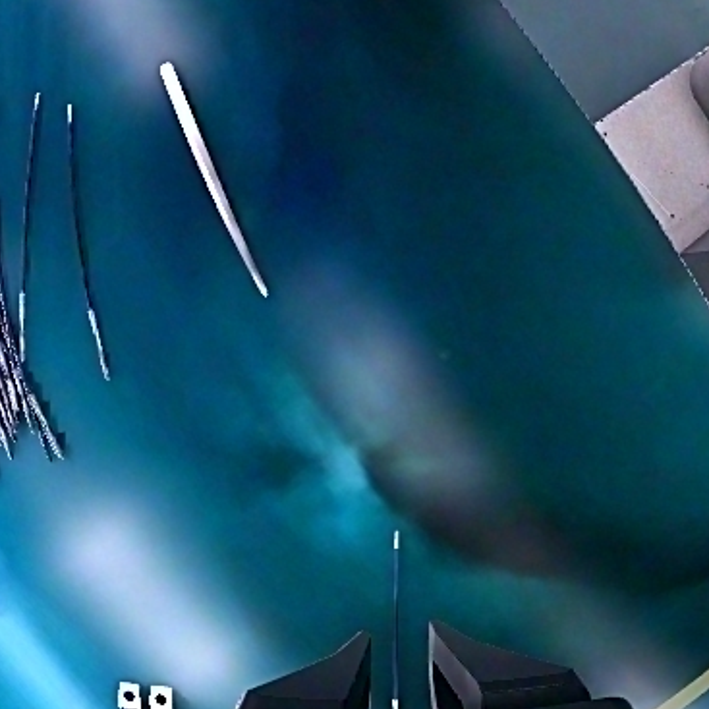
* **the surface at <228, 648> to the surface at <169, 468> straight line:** 7.1 cm
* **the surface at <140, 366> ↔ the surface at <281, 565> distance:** 8.1 cm
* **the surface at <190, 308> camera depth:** 19.0 cm
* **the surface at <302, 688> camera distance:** 10.7 cm
